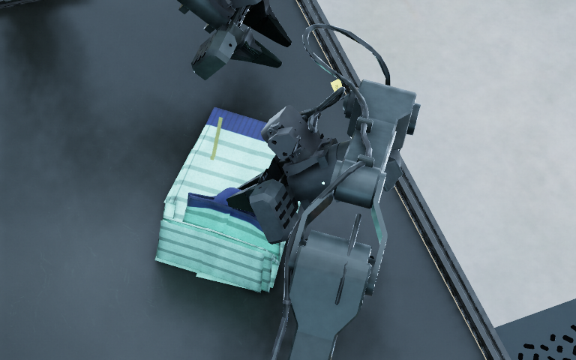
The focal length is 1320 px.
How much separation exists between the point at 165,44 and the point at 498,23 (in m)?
1.420

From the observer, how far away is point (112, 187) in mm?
1655

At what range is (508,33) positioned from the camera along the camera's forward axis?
3.039 m

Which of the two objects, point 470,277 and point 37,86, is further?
point 470,277

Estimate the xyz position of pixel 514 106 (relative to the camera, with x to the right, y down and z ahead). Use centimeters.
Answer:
(49.8, -16.1, 290.4)

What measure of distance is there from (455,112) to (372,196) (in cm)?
166.8

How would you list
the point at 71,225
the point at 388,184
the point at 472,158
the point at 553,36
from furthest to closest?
1. the point at 553,36
2. the point at 472,158
3. the point at 71,225
4. the point at 388,184

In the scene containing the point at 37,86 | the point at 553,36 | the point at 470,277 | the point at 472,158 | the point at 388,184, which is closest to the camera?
the point at 388,184

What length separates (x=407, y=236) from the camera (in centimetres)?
164.7

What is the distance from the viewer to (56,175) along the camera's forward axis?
5.441ft

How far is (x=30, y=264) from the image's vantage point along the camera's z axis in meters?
1.576

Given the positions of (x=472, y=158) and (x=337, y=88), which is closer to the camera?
(x=337, y=88)

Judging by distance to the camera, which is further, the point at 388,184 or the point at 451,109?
the point at 451,109

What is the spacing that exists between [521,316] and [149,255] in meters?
1.174

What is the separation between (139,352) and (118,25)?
0.516 m

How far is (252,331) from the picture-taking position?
1546 millimetres

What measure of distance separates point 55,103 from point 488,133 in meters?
1.343

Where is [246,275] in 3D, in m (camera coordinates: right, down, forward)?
(-0.049, 0.113, 1.553)

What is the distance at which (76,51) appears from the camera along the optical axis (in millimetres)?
1786

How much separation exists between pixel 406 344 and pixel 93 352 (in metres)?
0.364

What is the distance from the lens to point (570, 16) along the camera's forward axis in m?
3.088

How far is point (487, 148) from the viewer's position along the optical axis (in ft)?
9.269

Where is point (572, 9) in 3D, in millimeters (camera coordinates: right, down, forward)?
(669, -401, 3104)
